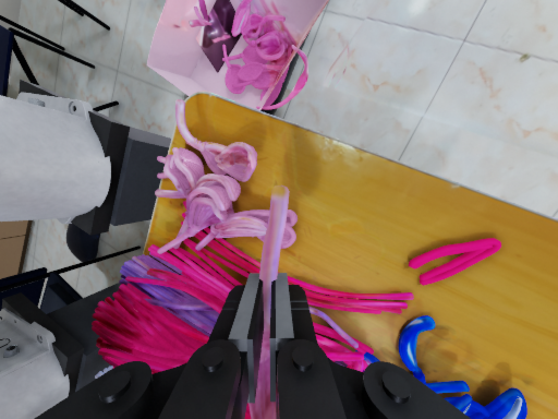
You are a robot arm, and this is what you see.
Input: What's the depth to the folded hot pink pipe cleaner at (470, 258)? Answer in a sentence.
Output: The estimated depth of the folded hot pink pipe cleaner at (470, 258) from the camera is 0.175 meters.
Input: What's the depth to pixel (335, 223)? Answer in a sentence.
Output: The estimated depth of pixel (335, 223) from the camera is 0.210 meters.
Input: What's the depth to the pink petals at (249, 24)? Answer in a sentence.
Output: The estimated depth of the pink petals at (249, 24) from the camera is 0.469 meters.
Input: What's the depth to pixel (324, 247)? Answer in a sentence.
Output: The estimated depth of pixel (324, 247) from the camera is 0.217 meters.
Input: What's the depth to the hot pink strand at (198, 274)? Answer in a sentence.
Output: The estimated depth of the hot pink strand at (198, 274) from the camera is 0.225 meters.
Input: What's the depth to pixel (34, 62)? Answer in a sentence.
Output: The estimated depth of pixel (34, 62) from the camera is 1.017 meters.
